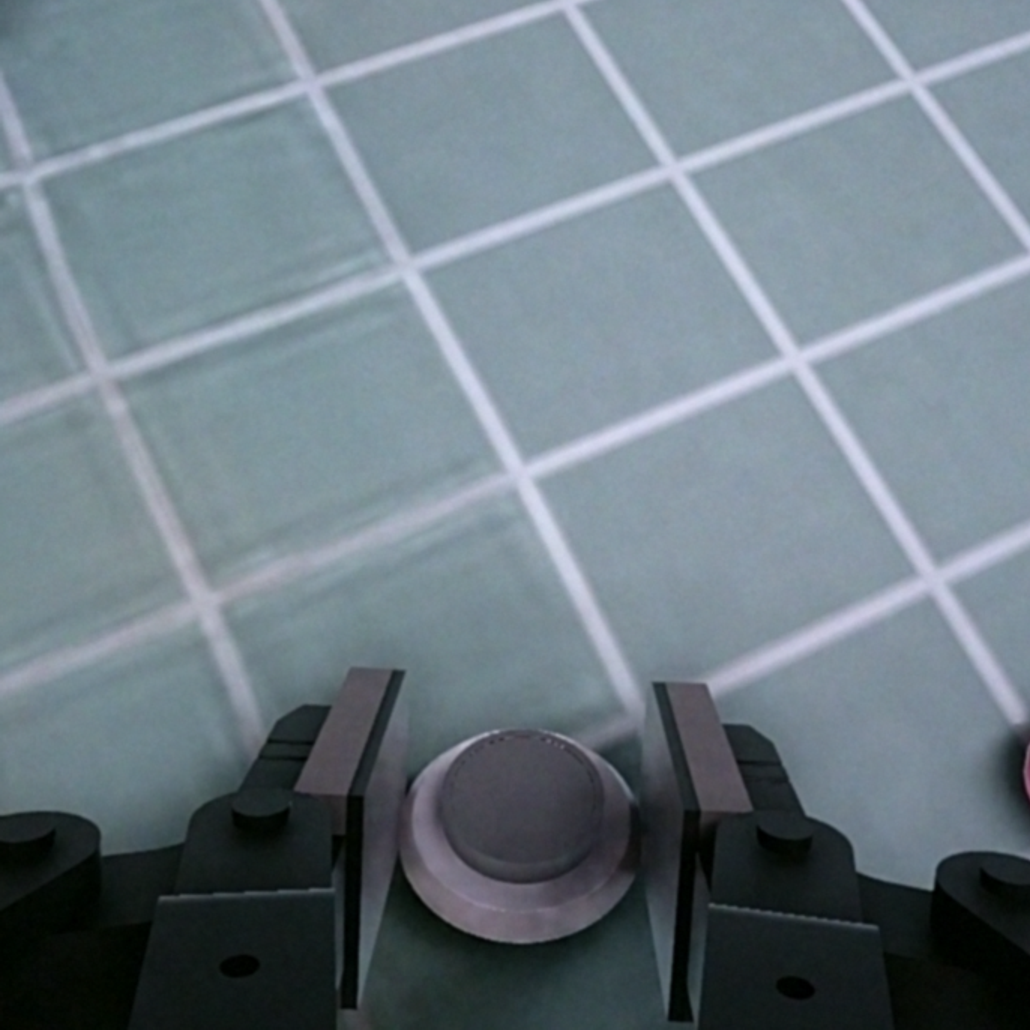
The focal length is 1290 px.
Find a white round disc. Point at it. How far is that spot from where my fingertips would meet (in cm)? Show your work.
Where the fingertips would meet: pixel (524, 772), depth ≈ 15.2 cm
White round disc: pixel (553, 855), depth ≈ 14.5 cm
Ahead = object depth - fingertip depth = 14.5 - 15.2 = -0.7 cm
Right of the fingertips ≈ 0.3 cm
Down from the fingertips ≈ 0.8 cm
Distance = sqrt(ahead^2 + right^2 + down^2) = sqrt((-0.7)^2 + 0.3^2 + 0.8^2) = 1.1 cm
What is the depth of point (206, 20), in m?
0.216
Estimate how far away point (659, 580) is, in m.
0.179
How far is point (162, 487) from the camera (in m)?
0.180
